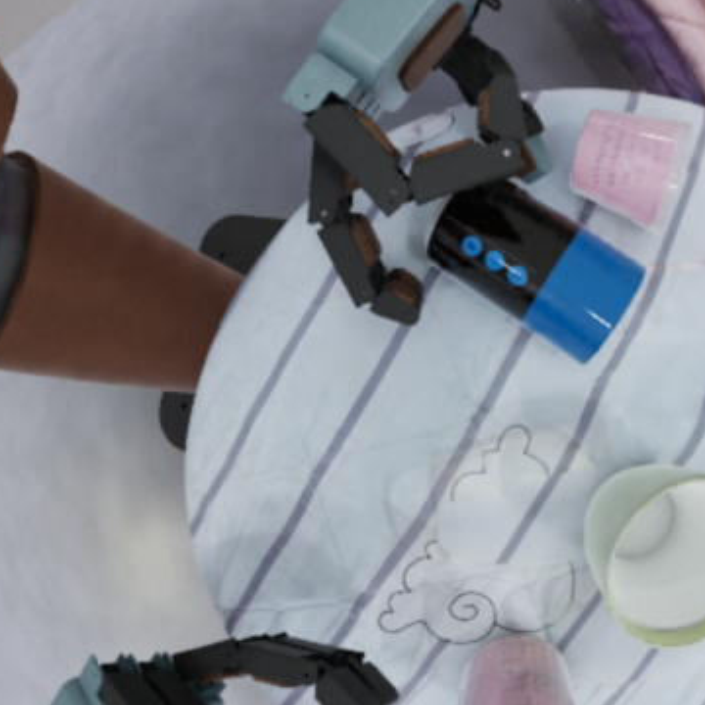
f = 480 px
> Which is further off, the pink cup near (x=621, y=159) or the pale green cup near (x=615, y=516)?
The pink cup.
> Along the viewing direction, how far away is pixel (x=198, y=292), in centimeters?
42.3 cm.
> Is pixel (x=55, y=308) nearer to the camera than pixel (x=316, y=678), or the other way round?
Pixel (x=316, y=678).
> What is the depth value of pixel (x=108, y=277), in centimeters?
31.0 cm.
